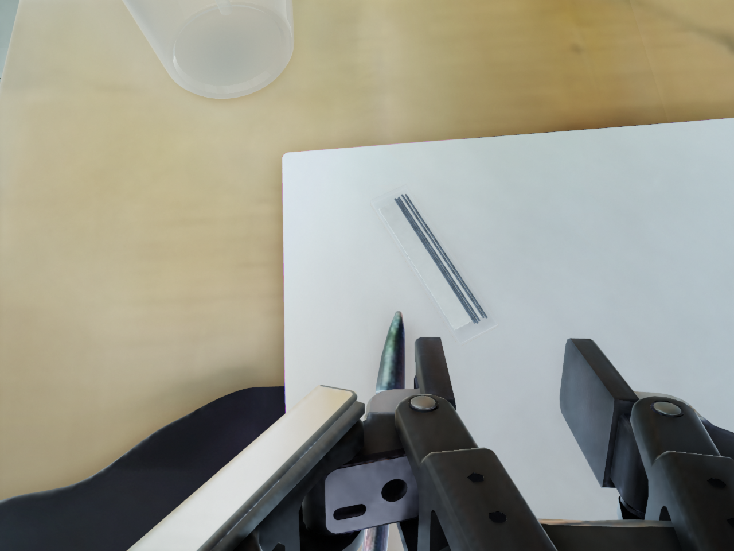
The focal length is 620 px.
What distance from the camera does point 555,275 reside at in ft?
0.743

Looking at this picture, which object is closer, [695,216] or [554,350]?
[554,350]

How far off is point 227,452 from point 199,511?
13.4 centimetres

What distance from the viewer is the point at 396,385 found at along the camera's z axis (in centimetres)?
20.0

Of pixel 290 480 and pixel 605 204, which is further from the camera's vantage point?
pixel 605 204

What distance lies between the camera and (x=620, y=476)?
12.7cm

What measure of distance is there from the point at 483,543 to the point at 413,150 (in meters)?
0.195

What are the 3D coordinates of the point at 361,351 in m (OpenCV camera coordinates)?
(-0.002, 0.027, 0.216)

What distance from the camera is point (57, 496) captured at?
0.637ft

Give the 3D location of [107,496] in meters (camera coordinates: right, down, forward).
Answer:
(-0.083, 0.071, 0.198)

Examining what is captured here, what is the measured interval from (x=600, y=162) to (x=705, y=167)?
0.041 meters

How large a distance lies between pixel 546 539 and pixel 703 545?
0.020 metres

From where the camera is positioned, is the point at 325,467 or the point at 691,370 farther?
the point at 691,370

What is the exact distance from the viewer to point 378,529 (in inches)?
7.22

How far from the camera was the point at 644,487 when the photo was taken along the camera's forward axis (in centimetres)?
12.1

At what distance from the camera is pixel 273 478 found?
9.2cm

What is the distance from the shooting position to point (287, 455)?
0.098 meters
